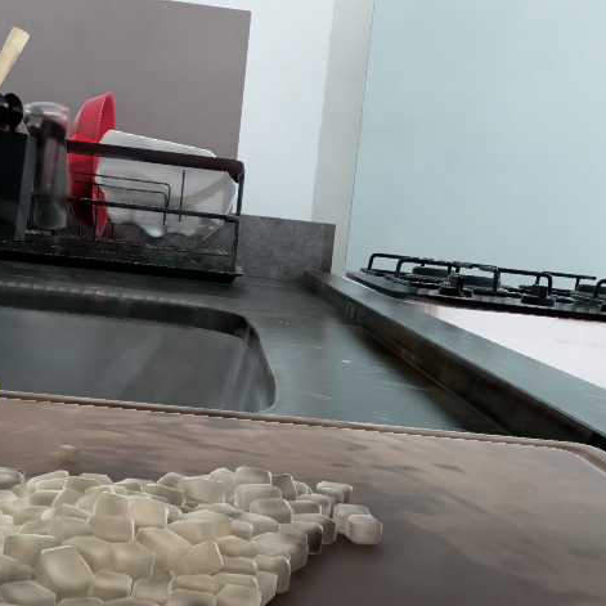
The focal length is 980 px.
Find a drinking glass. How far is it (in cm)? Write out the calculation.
Location: (54, 215)
Edge pixels: (46, 101), (47, 228)
Apparent span = √((47 - 46)² + (228 - 101)²) = 127 px
True span ≈ 16.3 cm
Distance from the camera = focal length · true span / apparent span = 980 · 16.3 / 127 = 125.8 cm
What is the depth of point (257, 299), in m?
1.077
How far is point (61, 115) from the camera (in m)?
1.209
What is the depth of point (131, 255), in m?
1.563
